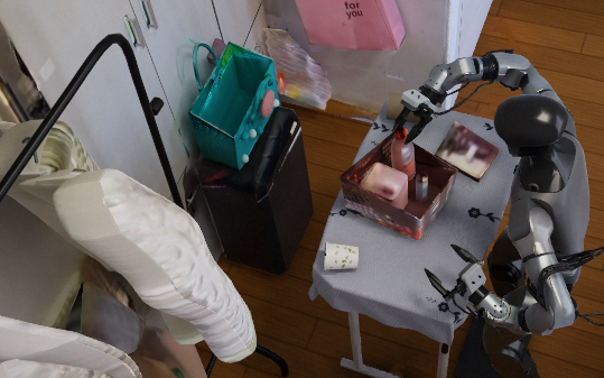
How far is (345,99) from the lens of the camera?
127.57 inches

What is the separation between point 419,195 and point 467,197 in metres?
0.131

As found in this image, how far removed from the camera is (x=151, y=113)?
172.3 cm

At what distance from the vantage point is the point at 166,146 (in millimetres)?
2389

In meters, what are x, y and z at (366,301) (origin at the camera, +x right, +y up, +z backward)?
(0.160, -0.276, -2.059)

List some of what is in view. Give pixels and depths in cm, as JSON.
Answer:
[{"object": "white leaf print paper cup", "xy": [342, 261], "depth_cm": 205.0}, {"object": "flat box", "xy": [460, 144], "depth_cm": 225.1}, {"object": "small tube", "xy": [419, 185], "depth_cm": 211.2}, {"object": "bottle", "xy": [405, 163], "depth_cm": 208.0}, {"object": "black suitcase", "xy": [268, 201], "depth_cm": 254.1}, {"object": "pink rounded block", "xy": [387, 189], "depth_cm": 205.3}]

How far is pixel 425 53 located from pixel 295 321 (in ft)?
3.346

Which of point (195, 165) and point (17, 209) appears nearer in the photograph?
point (17, 209)

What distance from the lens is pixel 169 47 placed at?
7.417 ft

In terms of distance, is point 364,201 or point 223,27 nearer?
point 364,201

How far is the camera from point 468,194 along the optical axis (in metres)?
2.181

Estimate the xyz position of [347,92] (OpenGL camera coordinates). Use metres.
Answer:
(0.176, 0.370, -3.201)

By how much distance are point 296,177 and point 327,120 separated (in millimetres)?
641

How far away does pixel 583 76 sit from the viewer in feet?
10.930

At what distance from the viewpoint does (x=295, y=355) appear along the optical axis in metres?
2.785

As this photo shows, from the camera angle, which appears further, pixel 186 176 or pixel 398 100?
pixel 186 176

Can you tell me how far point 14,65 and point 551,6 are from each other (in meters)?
2.571

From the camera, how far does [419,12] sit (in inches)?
107.19
